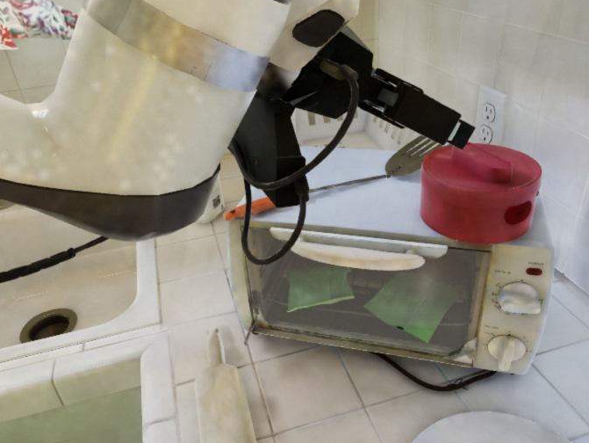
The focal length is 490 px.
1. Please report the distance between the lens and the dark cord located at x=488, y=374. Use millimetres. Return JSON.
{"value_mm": 606}
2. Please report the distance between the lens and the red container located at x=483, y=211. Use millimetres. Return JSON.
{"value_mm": 486}
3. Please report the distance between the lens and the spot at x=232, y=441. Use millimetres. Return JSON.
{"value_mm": 499}
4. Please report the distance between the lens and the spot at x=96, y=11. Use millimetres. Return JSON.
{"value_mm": 223}
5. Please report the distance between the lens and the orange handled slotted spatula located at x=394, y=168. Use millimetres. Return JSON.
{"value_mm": 650}
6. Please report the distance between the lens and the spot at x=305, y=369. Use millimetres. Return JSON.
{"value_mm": 643}
